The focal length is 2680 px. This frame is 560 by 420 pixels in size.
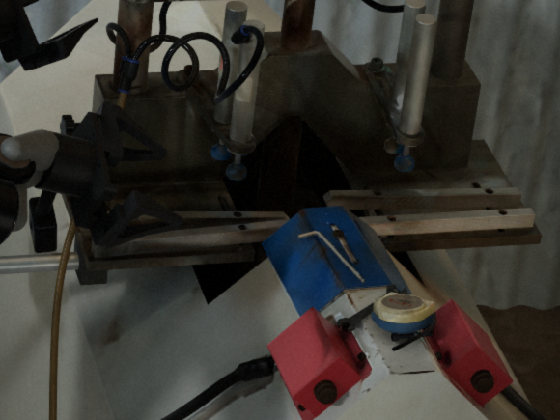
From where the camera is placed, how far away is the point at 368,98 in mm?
3458

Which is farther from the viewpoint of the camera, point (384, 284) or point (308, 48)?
point (308, 48)

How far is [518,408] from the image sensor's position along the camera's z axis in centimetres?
334.1

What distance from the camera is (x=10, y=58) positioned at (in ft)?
9.085

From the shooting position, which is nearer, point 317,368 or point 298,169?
point 317,368

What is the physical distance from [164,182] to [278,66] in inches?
8.44

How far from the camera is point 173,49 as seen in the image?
320.7 cm

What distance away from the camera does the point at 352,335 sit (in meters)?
3.110

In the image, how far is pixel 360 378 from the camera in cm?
305.7

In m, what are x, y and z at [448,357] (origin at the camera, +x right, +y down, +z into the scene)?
(0.194, 0.170, 3.092)

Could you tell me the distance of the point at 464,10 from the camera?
343.6cm

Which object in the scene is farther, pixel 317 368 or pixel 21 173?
pixel 317 368

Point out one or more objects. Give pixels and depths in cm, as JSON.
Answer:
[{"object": "hex key", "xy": [361, 278], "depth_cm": 318.7}, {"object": "tape measure", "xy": [389, 312], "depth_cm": 307.7}]

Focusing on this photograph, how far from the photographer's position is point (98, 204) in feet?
8.502

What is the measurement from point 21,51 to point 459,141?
933 mm

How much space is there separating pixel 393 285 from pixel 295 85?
36.1cm

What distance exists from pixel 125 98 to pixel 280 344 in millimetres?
404

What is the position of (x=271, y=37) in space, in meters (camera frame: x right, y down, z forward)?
(-0.010, -0.221, 3.428)
